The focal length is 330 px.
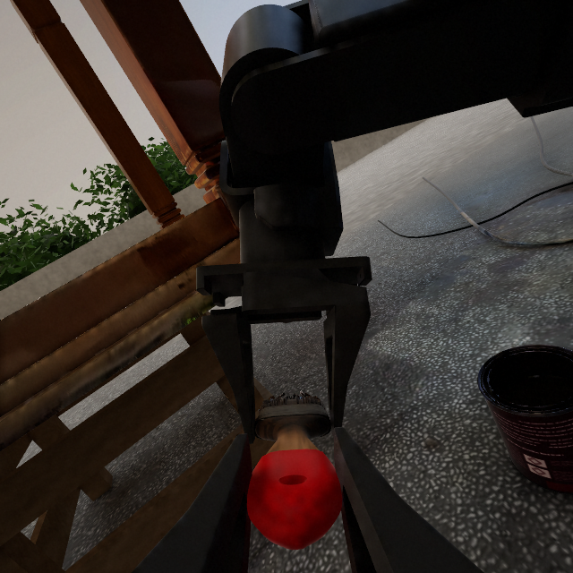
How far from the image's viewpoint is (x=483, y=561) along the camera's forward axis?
352mm

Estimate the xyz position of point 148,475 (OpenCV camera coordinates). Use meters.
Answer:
(-0.333, 0.456, 0.802)

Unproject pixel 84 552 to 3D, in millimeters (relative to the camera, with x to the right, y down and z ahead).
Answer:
(-412, 543, 679)

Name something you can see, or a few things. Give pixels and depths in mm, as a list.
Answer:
- red-tipped paintbrush (295, 486): 86 mm
- hose (481, 228): 1014 mm

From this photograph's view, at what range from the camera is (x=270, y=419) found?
0.191 meters

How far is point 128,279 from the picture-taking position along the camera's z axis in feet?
1.128

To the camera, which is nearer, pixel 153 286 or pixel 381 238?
pixel 153 286

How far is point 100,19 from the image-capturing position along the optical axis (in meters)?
0.348

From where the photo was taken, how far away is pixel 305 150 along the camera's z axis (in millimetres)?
198

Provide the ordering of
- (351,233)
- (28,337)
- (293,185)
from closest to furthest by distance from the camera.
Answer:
1. (293,185)
2. (28,337)
3. (351,233)

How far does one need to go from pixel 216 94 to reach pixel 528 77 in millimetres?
304

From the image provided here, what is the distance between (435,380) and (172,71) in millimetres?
610

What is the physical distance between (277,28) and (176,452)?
89.4 centimetres

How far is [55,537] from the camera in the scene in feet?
2.078

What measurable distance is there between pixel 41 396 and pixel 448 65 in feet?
1.237

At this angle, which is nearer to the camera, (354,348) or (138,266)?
(354,348)

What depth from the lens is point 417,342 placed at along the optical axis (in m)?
0.725

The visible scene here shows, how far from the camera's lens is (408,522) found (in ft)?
0.194
